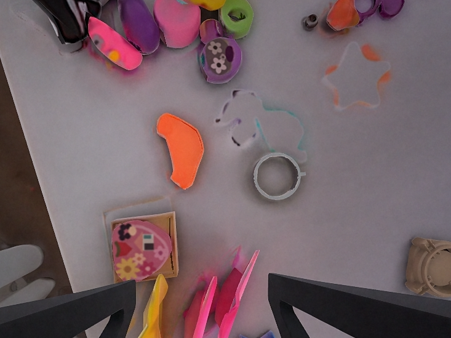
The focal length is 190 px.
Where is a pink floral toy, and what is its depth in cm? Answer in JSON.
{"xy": [148, 234], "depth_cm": 15.6}
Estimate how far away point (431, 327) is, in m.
0.030
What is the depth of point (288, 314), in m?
0.080
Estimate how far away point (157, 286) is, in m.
0.141
